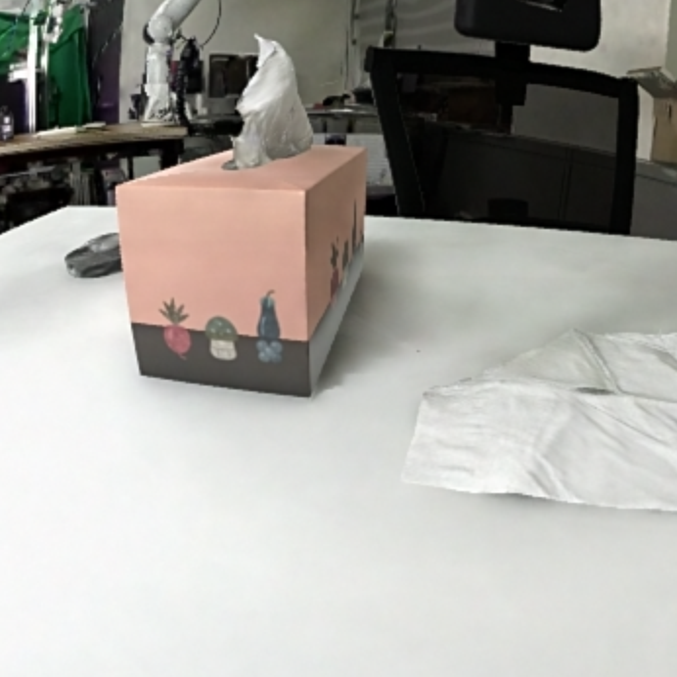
Input: Does the grey disc near [83, 265] appear closer to the camera than the pink tissue box near [269, 249] in this picture?
Output: no
Input: Tell me the distance from the camera to the white tissue near [488, 433]. Don't use digits.
Output: twenty-five centimetres
Input: depth check: the spot at [625, 251] vs the spot at [267, 615], which is farther
Output: the spot at [625, 251]
